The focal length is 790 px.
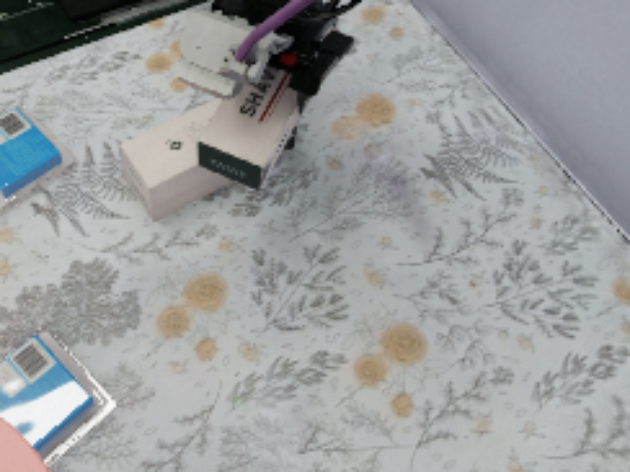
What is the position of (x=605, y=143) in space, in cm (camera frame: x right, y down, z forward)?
(29.0, -9.5, 82.7)

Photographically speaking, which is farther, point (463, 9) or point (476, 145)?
point (463, 9)

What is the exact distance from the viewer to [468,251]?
77.1cm

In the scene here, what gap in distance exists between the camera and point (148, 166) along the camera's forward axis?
0.701 metres

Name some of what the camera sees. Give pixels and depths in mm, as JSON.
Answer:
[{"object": "small box", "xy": [174, 202], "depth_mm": 742}]

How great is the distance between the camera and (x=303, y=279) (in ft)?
2.418

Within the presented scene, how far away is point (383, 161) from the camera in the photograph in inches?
32.06

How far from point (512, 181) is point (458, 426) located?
0.262m

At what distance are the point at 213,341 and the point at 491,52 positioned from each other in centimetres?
47.5

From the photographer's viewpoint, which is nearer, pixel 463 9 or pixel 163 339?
pixel 163 339

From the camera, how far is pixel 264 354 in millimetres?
697

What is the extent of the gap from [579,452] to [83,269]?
0.449m

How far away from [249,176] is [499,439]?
0.979 feet

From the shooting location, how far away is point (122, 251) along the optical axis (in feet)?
2.397

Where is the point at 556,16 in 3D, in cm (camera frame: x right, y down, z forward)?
(24.1, -22.1, 80.7)

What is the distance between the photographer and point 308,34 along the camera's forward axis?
549 mm

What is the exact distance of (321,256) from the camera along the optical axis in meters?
0.751

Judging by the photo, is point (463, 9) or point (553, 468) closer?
point (553, 468)
